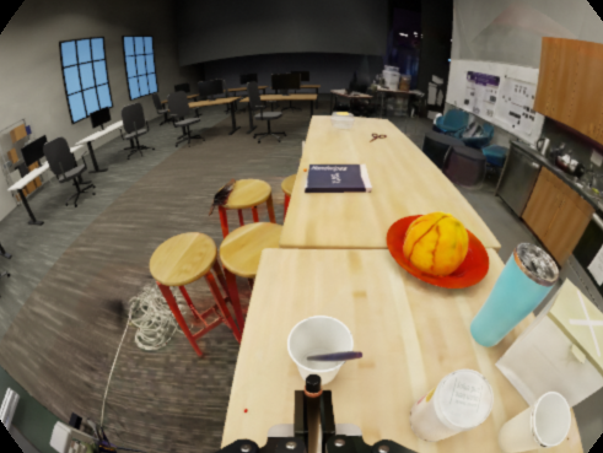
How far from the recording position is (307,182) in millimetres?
786

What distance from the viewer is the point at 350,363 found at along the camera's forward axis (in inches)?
12.99

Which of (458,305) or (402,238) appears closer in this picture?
(458,305)

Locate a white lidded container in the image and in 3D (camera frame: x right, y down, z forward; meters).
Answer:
[425,427], at (0.150, 0.246, 0.206)

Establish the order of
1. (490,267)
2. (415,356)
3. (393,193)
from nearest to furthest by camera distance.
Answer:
(415,356) < (490,267) < (393,193)

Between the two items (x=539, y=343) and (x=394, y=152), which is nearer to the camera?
(x=539, y=343)

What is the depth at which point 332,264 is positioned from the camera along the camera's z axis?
0.507 meters

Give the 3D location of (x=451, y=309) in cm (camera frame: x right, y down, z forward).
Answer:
(28.2, 15.8, 39.3)

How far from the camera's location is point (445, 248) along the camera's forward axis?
0.408m

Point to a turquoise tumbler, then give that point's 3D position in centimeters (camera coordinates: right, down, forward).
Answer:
[502,300], at (29.4, 10.8, 26.9)

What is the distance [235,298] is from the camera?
3.536 ft

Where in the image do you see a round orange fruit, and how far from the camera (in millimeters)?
(445,244), 409 millimeters

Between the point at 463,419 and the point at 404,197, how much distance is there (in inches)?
26.15

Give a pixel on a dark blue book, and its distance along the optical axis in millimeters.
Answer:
[357, 182], 785 millimeters

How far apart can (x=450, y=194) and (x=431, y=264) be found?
1.543ft

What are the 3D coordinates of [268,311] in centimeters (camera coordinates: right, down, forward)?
(-5.8, 14.8, 41.5)

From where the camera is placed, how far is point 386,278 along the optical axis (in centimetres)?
47.1

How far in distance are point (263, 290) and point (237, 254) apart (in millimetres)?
566

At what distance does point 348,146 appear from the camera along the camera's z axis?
1145 mm

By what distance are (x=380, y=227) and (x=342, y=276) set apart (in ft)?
0.659

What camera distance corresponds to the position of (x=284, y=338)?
1.217 ft
